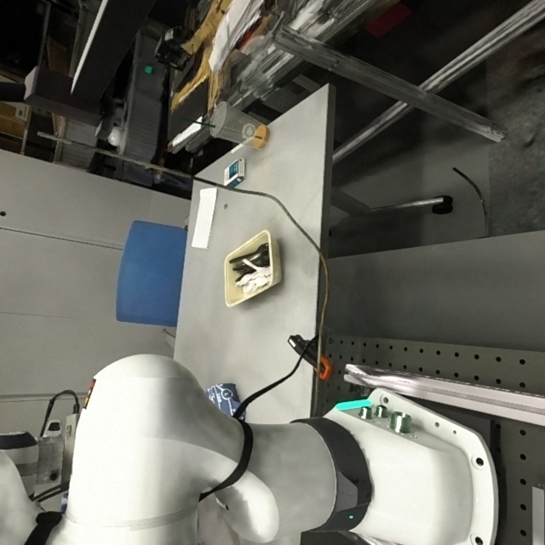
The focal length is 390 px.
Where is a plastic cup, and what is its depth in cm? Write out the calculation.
Pixel: (253, 129)
Edges: (242, 144), (251, 116)
Apparent size = sqrt((251 - 242)**2 + (144 - 116)**2) = 29 px
True size ~ 7.8 cm
Depth = focal length * true size / apparent size = 390 * 7.8 / 29 = 104.9 cm
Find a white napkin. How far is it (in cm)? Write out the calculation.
Pixel: (200, 234)
Edges: (199, 247), (209, 188)
Apparent size = sqrt((209 - 199)**2 + (247 - 188)**2) = 60 px
True size ~ 21.6 cm
Depth = focal length * true size / apparent size = 390 * 21.6 / 60 = 140.4 cm
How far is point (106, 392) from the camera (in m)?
0.322
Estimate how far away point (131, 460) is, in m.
0.301
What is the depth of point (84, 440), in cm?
31.3
